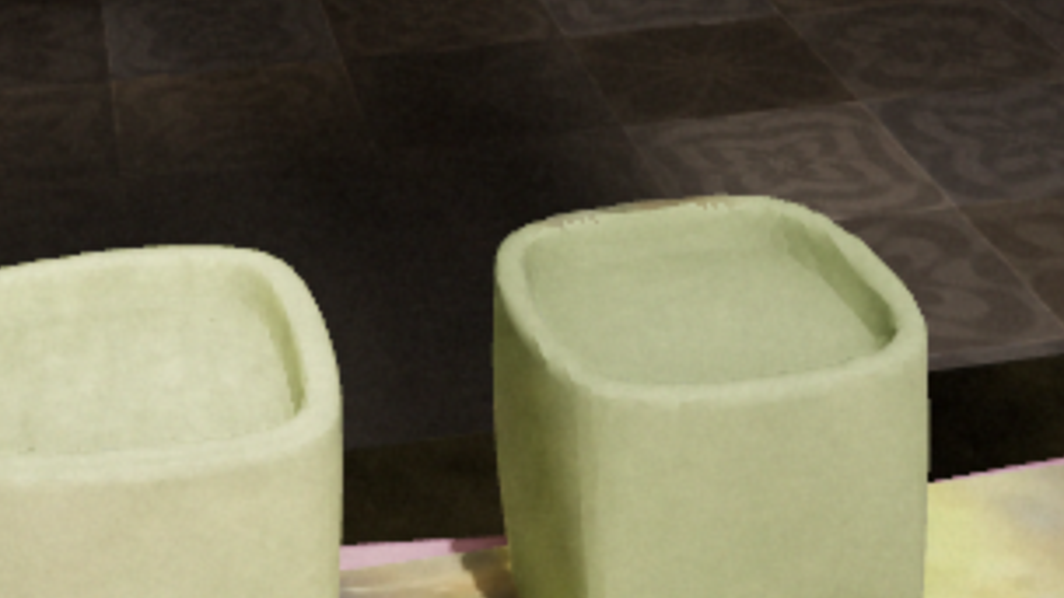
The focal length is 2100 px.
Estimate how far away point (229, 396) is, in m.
0.42
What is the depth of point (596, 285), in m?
0.45
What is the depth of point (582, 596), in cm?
42.3
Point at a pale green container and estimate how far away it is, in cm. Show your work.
Position in the image: (719, 330)
Endpoints: (501, 479), (927, 479)
Span in the image = 927 − 501 = 426 px
True span ≈ 9.2 cm
Depth = focal length × true span / span in the image = 2100 × 9.2 / 426 = 45.4 cm
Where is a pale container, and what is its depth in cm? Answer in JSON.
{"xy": [61, 515], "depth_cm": 38.4}
